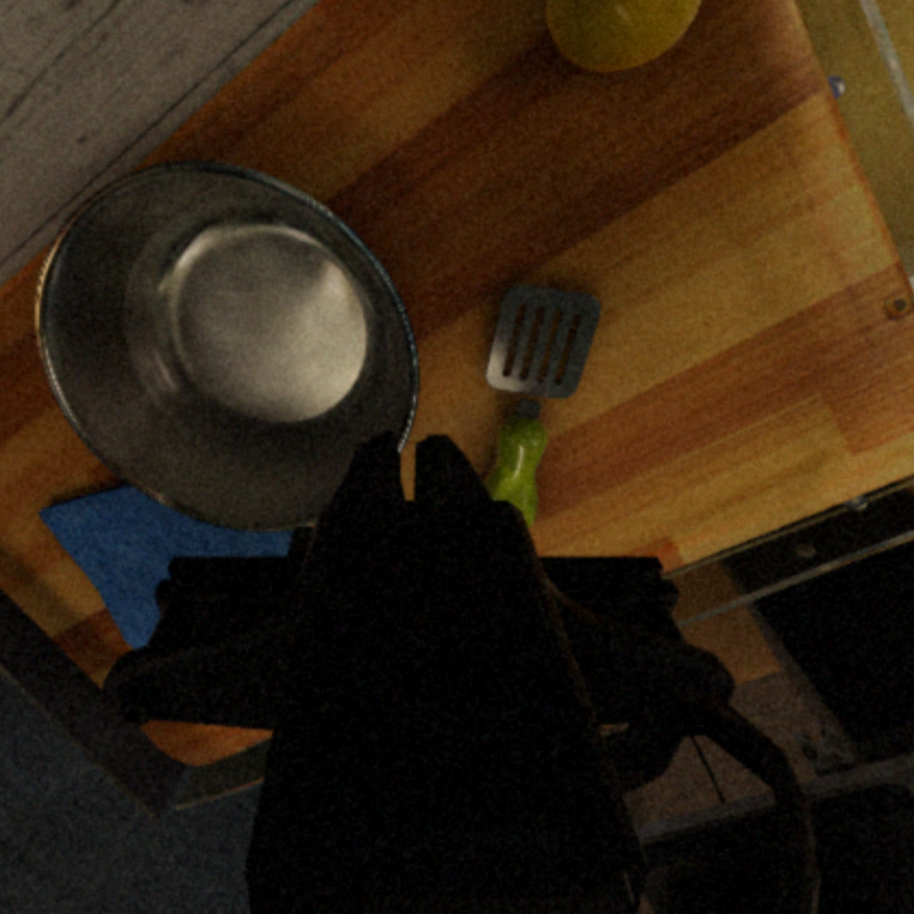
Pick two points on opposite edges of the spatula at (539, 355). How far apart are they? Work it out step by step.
Actual size ≈ 4.0 cm
Edges: (531, 393), (554, 288)
Size in pixels = √((554 - 531)² + (393 - 288)²) = 107 px
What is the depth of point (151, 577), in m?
0.247
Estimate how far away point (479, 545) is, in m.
0.066
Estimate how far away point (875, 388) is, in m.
0.185
